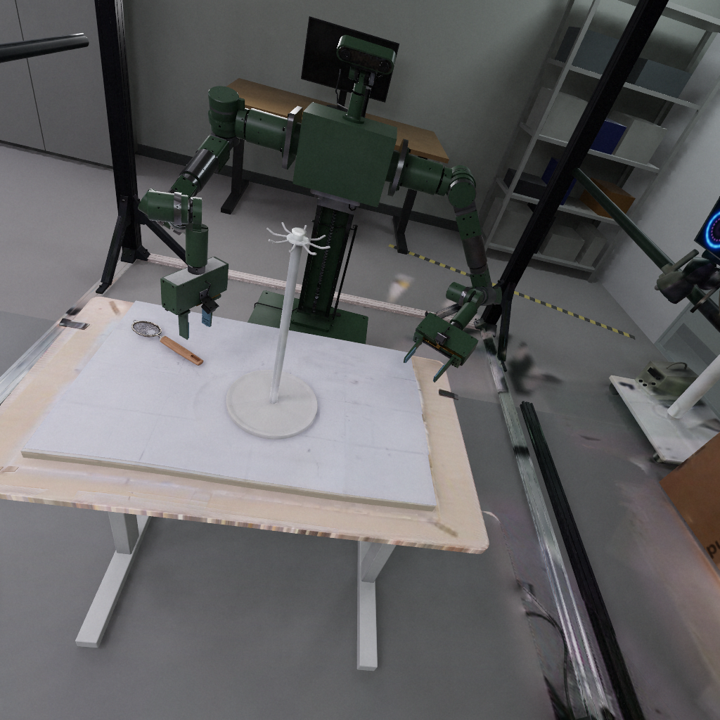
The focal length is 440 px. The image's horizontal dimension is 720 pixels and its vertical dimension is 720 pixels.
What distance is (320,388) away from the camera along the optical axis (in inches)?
43.17

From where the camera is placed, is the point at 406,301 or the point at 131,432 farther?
the point at 406,301

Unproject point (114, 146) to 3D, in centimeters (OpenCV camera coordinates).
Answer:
(-115.1, -100.0, 204.7)

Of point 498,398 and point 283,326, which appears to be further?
point 498,398

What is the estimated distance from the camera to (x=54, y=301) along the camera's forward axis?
2014mm

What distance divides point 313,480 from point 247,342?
446mm

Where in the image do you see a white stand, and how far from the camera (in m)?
[273,417], 0.973 m

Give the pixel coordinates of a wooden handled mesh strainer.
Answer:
(182, 351)

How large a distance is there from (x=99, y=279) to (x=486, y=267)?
1.898 meters

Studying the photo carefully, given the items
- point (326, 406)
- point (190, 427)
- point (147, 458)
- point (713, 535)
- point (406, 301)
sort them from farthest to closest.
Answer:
point (406, 301)
point (713, 535)
point (326, 406)
point (190, 427)
point (147, 458)

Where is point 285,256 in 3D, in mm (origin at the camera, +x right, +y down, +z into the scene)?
(-483, -671, 2848)

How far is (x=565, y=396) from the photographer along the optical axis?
241.2 cm

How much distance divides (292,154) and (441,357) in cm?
140.3

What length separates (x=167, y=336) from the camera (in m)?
1.102

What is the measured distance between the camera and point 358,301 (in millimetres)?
2597

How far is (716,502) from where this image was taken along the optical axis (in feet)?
5.859

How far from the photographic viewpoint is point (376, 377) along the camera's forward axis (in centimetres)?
118.3

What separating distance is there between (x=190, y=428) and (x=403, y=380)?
1.840 feet

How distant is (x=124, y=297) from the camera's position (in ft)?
7.074
